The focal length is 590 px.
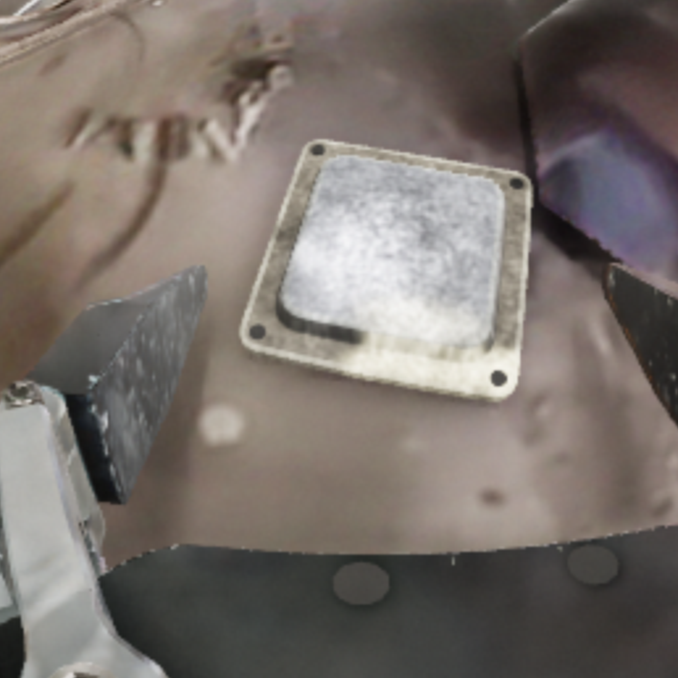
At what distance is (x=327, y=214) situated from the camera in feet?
0.47

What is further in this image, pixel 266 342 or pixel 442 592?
pixel 266 342

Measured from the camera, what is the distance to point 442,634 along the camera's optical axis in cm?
4.2

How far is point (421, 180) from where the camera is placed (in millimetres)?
145

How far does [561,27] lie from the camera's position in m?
0.15

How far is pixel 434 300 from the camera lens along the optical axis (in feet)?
0.43

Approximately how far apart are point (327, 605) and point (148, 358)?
2.35 inches

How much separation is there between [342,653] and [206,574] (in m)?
0.01

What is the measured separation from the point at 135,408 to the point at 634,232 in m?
0.12

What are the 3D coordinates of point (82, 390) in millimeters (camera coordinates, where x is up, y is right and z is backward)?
(-8, -34, -74)

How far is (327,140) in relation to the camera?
0.16 metres

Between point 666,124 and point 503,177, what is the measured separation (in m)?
0.05

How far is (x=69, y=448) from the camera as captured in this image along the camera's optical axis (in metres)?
0.07

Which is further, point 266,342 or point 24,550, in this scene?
point 266,342

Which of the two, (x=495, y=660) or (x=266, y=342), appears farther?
(x=266, y=342)

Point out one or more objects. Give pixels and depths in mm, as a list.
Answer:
- grey square plate (411, 282): 134 mm

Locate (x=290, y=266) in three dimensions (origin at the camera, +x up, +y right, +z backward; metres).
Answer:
(0.017, -0.011, -0.138)

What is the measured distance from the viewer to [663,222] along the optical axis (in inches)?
4.88
